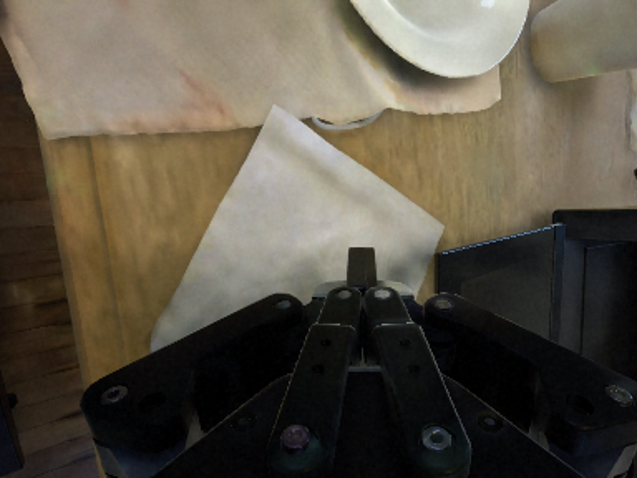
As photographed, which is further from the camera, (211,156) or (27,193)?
(27,193)

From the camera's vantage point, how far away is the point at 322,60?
210 mm

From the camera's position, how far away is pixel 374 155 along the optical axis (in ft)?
0.765

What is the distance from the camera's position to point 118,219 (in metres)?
0.175

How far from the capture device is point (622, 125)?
14.71 inches

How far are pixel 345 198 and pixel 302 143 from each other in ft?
0.132

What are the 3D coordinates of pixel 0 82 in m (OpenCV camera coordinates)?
(-0.659, -0.329, 0.875)

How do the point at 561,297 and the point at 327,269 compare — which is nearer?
the point at 327,269

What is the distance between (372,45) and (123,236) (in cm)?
17.0

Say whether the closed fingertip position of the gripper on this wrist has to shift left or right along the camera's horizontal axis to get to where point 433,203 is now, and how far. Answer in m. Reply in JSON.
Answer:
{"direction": "right", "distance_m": 0.061}

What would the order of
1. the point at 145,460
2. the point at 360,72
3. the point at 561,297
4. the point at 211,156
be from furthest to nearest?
1. the point at 561,297
2. the point at 360,72
3. the point at 211,156
4. the point at 145,460

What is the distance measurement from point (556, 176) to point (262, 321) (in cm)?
32.3

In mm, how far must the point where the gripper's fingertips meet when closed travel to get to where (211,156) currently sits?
90

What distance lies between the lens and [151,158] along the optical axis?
179 millimetres

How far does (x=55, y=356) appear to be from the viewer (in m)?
0.950

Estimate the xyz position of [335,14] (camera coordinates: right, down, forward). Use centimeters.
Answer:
(1.0, -12.5, 21.2)

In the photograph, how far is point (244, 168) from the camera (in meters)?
0.195

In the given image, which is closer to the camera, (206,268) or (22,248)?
(206,268)

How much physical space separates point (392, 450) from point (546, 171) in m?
0.323

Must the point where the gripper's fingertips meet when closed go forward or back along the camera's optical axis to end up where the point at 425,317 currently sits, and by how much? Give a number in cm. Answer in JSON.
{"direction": "back", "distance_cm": 5.4}

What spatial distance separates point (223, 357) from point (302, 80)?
15.6 centimetres

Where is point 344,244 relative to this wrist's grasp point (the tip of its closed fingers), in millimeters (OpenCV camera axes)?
(-3, -8, 59)

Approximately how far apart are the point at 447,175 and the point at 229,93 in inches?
6.05

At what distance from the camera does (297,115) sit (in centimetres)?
20.6

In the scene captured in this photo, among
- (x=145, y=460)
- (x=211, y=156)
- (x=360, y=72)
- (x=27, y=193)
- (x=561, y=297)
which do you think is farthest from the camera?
(x=27, y=193)

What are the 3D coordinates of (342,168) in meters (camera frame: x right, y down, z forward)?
(0.015, -0.041, 0.222)

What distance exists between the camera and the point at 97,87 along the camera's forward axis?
0.545ft
